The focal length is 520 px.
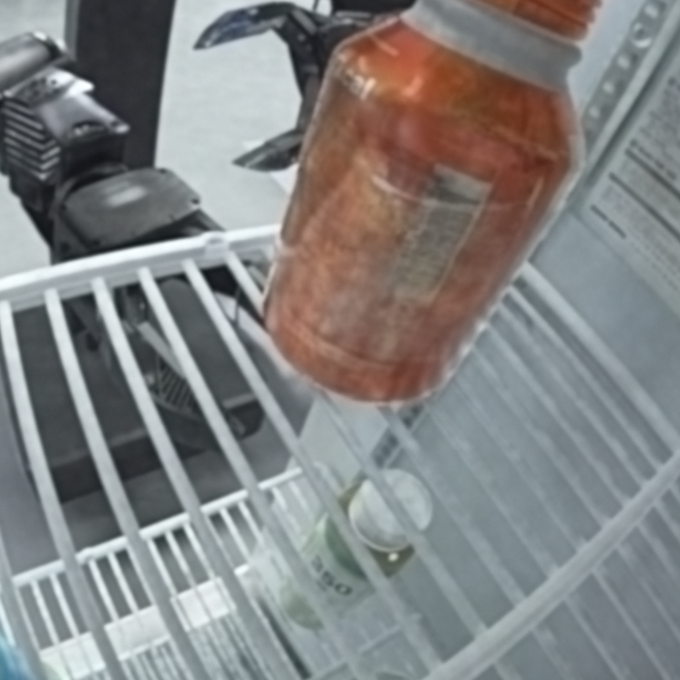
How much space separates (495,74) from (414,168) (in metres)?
0.025

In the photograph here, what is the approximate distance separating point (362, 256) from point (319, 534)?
0.210 meters

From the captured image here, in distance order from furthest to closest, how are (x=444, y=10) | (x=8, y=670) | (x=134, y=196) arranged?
(x=134, y=196) → (x=8, y=670) → (x=444, y=10)

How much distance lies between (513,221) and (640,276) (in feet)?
0.453

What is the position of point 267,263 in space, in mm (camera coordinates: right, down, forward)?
(-42, -44, 295)

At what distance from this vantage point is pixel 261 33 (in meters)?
0.377

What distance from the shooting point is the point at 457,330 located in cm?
12.8

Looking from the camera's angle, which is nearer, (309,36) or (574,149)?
(574,149)

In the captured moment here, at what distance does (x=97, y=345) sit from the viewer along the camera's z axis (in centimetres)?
105.4

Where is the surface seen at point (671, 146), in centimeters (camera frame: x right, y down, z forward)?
(13.7, -8.5, 17.5)

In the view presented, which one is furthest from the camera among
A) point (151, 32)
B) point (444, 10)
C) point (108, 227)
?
point (151, 32)

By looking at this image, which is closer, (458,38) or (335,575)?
(458,38)

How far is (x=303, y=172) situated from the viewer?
121 mm

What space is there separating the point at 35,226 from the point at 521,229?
13.12 inches

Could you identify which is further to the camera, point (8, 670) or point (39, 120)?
point (39, 120)

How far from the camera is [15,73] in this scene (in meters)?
0.294

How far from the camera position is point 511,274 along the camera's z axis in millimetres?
122

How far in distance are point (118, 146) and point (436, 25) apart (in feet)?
0.789

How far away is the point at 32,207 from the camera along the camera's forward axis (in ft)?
1.027

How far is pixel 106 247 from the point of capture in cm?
24.0

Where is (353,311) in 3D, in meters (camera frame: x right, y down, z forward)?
(0.003, -0.007, 0.125)

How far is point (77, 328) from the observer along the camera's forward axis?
359mm

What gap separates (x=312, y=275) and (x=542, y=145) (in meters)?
0.063
